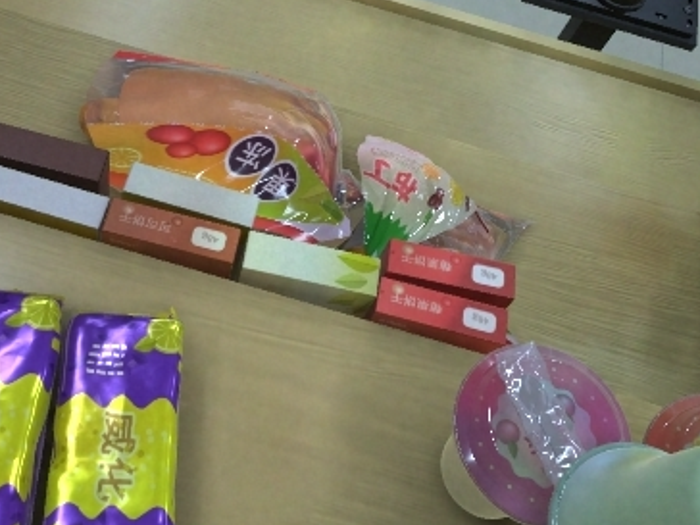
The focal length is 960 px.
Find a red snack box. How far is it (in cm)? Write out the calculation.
Location: (406, 314)
Opposite edges: (375, 300), (505, 334)
Span in the image = sqrt((505 - 375)^2 + (334 - 300)^2) = 134 px
Physical span: about 7.9 cm
Depth = focal length * physical span / span in the image = 960 * 7.9 / 134 = 56.6 cm
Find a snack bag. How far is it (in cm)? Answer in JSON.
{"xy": [425, 208], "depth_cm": 69.8}
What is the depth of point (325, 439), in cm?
52.9
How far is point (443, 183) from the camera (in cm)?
71.1
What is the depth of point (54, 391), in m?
0.520
